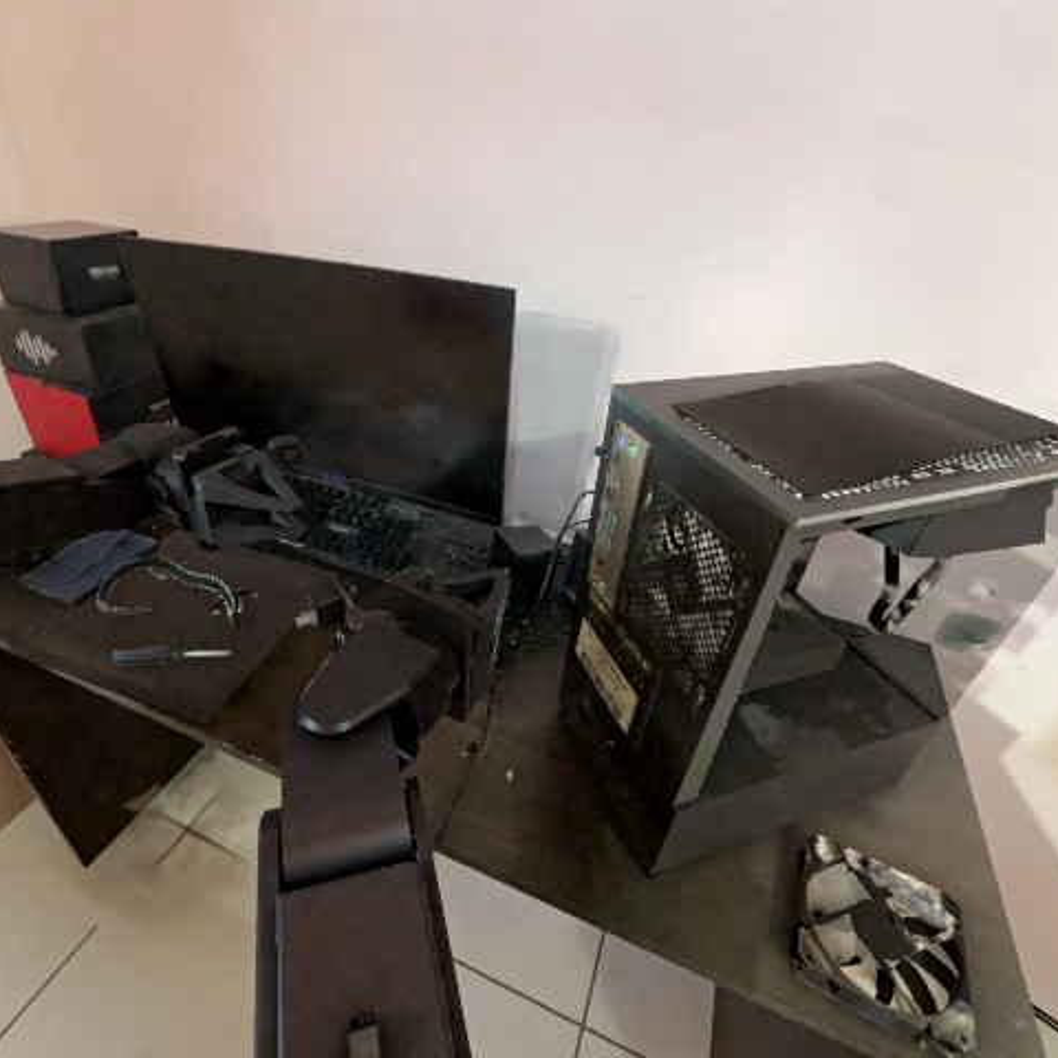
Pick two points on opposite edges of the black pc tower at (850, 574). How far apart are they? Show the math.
Real span ≈ 41.3 cm
Edge pixels: (815, 813), (883, 361)
Apparent span = √((883 - 815)² + (813 - 361)²) = 457 px
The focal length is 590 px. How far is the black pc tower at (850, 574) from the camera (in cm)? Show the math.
Distance from the camera = focal length · real span / apparent span = 590 · 41.3 / 457 = 53.3 cm
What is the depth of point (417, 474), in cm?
83.0
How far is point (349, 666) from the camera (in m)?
0.34
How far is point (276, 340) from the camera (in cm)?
77.9
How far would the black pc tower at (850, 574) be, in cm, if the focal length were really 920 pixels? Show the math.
Distance from the camera = focal length · real span / apparent span = 920 · 41.3 / 457 = 83.1 cm
